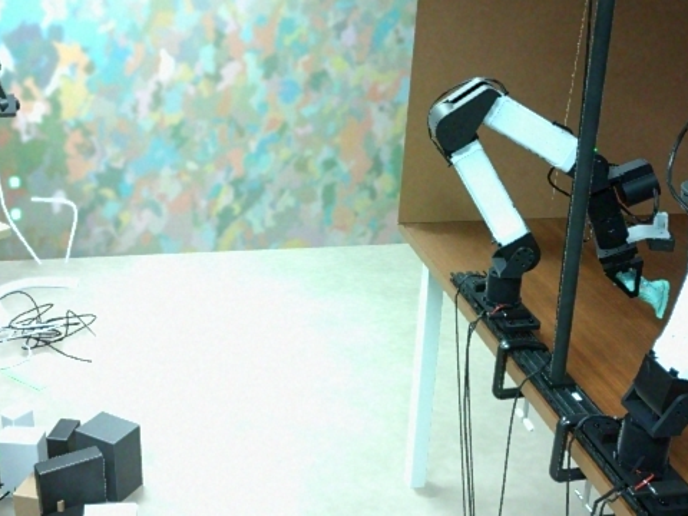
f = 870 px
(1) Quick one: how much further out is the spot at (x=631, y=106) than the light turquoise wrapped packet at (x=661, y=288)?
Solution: 0.51 m
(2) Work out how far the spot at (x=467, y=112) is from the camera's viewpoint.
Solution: 1.41 m
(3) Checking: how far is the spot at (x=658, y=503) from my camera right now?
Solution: 1.06 m
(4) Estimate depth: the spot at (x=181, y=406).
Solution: 2.67 m
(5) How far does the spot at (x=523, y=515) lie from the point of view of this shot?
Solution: 2.26 m
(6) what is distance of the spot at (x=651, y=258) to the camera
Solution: 1.96 m
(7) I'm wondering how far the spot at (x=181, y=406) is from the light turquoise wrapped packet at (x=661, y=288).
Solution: 1.58 m
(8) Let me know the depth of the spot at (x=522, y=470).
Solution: 2.44 m
